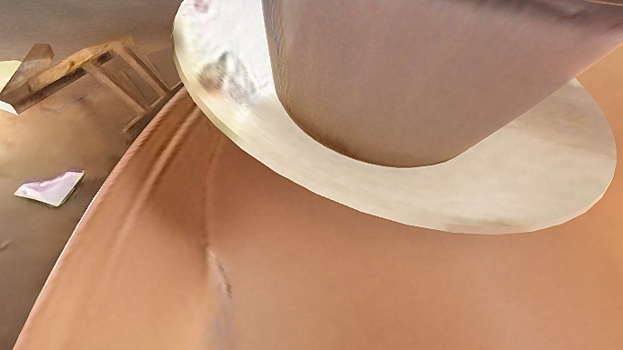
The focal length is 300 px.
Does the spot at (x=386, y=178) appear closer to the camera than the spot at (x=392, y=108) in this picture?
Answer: no
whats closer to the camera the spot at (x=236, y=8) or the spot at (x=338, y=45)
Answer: Should be the spot at (x=338, y=45).
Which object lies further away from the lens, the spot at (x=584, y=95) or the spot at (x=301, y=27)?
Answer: It would be the spot at (x=584, y=95).
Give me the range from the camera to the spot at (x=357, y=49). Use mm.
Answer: Maybe 73 millimetres.
